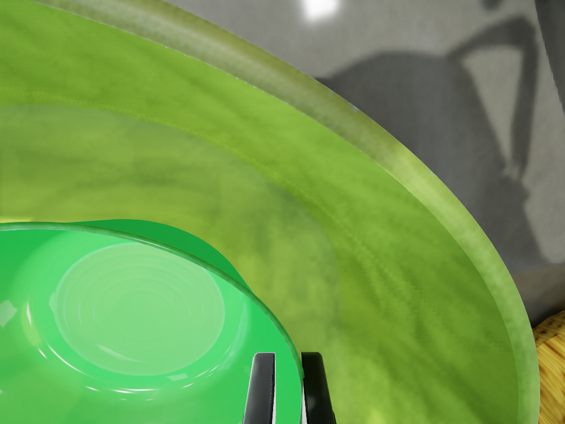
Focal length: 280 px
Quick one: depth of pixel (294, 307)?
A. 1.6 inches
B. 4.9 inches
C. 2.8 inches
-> B.
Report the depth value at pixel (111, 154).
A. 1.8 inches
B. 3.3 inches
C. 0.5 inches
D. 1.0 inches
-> B.
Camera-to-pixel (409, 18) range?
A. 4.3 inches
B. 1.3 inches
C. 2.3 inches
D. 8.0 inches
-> A.
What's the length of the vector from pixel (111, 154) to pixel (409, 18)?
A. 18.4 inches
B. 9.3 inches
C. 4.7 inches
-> C.
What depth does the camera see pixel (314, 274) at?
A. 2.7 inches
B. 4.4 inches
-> B.
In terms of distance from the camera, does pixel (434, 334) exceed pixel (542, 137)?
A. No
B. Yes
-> A.
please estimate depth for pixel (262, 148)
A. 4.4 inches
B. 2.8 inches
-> B.
